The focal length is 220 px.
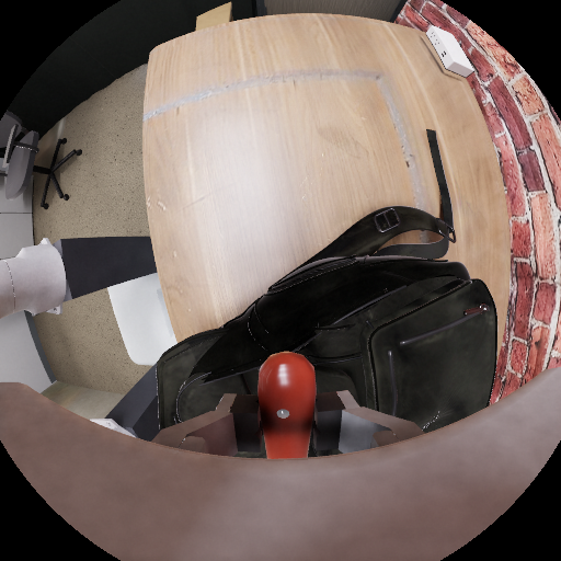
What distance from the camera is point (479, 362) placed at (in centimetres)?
16.0

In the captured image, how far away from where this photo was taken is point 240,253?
32.0cm

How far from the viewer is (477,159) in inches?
10.96

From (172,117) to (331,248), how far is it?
1.138ft

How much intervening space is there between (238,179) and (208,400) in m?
0.300

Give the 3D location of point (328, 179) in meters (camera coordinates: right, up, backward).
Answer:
(0.070, 0.149, -0.299)

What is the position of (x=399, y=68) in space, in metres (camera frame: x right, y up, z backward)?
(0.235, 0.419, -0.249)

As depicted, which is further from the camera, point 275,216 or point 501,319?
point 501,319

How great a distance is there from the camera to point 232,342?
230 mm

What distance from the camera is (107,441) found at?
0.087 ft

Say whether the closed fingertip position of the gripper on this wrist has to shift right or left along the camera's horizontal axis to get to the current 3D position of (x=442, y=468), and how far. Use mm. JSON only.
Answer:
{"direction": "right", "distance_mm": 24}

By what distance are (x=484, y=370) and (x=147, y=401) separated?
2.563 ft

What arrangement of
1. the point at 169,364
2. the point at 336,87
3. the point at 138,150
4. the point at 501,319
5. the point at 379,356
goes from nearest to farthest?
the point at 379,356
the point at 169,364
the point at 336,87
the point at 501,319
the point at 138,150

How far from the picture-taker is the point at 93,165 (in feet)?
3.473

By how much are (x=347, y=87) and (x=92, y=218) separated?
1.682m

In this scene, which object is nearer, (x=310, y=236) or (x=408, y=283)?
(x=408, y=283)

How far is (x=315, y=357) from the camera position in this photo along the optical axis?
20.5cm

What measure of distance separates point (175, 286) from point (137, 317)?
29.05 inches

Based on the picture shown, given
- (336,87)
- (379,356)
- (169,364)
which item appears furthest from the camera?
(336,87)

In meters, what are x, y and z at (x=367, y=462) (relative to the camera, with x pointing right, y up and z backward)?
(0.015, -0.031, -0.027)

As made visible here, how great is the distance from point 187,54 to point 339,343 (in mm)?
562

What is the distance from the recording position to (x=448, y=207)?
0.936ft

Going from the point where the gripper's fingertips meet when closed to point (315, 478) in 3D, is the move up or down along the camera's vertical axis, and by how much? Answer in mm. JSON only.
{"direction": "up", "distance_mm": 21}

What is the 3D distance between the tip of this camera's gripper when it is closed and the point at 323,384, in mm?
134

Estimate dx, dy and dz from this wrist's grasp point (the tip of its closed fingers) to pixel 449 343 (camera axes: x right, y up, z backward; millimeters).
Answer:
(163, -9, -87)

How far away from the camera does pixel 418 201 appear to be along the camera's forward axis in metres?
0.301
